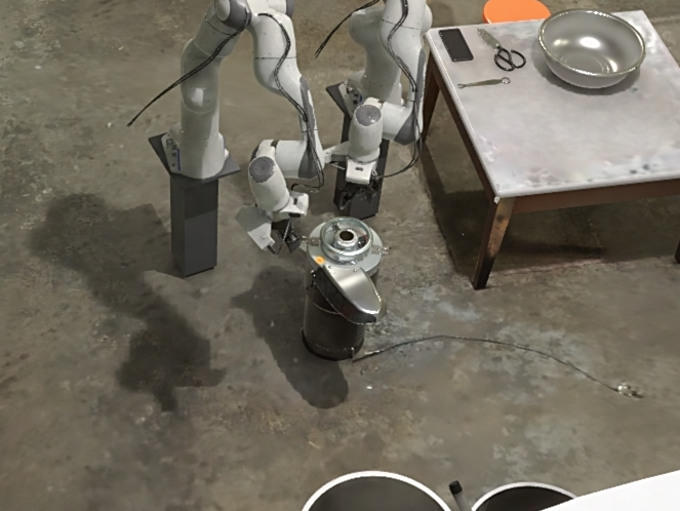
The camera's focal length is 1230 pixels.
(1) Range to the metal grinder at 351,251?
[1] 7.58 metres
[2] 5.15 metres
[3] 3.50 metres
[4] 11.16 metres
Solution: 3
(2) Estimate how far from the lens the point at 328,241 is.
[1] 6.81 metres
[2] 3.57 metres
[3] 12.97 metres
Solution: 2
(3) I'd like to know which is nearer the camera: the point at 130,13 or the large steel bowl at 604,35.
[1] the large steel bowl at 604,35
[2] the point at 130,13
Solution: 1
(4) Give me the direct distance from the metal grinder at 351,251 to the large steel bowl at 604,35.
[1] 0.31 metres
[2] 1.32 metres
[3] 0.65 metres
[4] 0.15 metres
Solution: 2
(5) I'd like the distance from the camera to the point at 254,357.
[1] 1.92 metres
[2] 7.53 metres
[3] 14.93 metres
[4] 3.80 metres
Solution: 4
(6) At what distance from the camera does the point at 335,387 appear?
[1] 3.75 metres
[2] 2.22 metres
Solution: 1
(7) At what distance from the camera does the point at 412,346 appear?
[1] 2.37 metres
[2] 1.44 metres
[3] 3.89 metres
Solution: 3
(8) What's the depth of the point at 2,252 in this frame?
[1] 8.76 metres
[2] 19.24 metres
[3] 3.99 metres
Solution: 3
